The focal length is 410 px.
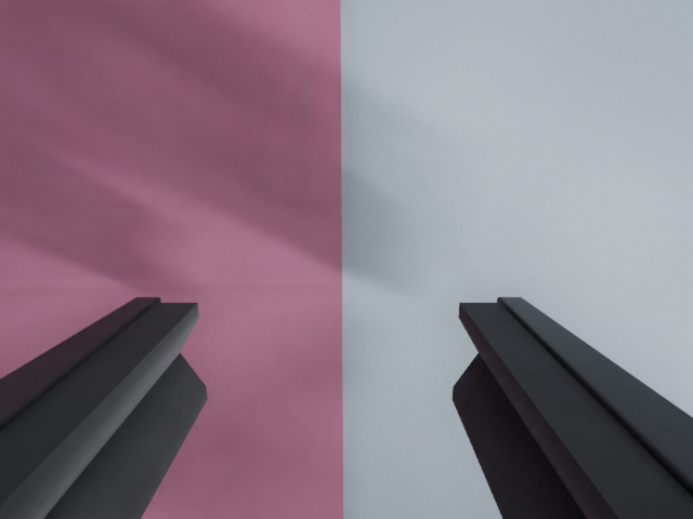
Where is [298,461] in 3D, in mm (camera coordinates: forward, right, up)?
(143, -17, -71)

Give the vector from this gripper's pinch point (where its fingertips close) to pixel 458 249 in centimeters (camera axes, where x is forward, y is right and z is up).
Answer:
(2.8, 3.4, 2.0)

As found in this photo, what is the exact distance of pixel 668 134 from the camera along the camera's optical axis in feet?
0.33

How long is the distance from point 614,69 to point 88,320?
0.496ft

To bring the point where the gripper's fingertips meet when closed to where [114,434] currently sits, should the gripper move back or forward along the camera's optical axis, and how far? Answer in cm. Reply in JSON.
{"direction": "back", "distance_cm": 2.6}

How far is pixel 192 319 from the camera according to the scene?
2.97 inches

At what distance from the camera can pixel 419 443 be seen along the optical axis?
143mm

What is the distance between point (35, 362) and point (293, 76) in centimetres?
7.3

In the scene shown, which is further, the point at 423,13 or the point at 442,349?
the point at 442,349

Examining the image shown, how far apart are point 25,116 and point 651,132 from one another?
0.15 m

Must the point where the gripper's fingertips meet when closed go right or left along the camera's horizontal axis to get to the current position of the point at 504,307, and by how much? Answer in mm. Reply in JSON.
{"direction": "right", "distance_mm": 32}

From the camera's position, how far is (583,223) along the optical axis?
10.9 cm

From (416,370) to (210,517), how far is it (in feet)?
0.33

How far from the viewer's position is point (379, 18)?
0.291 feet

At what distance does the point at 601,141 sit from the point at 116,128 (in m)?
0.12

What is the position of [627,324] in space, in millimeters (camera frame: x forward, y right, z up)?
(122, 84, -20)

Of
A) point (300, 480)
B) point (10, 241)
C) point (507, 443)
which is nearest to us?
point (507, 443)

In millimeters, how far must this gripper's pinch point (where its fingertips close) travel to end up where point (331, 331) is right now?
38

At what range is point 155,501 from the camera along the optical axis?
0.498 ft

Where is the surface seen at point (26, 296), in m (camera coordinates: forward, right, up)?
(0.115, -0.090, -0.011)

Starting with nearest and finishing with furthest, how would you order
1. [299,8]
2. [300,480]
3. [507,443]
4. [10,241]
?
[507,443] < [299,8] < [10,241] < [300,480]

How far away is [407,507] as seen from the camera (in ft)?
0.52

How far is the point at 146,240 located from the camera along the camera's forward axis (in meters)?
0.11

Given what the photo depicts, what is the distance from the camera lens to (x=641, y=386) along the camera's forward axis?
0.05 metres

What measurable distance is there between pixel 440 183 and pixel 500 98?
2.3 centimetres

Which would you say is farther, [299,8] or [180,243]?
[180,243]
